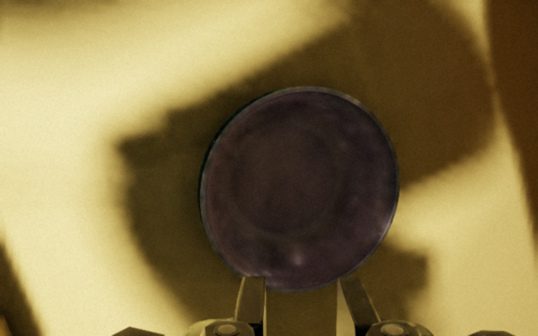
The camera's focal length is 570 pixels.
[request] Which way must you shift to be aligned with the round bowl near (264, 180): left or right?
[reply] left
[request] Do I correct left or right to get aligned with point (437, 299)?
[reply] right
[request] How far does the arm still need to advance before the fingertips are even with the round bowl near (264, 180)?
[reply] 183 mm
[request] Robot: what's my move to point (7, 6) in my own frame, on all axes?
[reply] left 152 mm, up 108 mm, forward 160 mm
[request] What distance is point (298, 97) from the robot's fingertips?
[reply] 171 mm
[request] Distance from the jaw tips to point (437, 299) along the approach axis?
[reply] 233 mm
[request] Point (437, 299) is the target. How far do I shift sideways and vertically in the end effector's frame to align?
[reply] right 112 mm, down 87 mm
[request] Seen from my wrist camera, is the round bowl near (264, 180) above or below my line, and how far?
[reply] up 8 mm
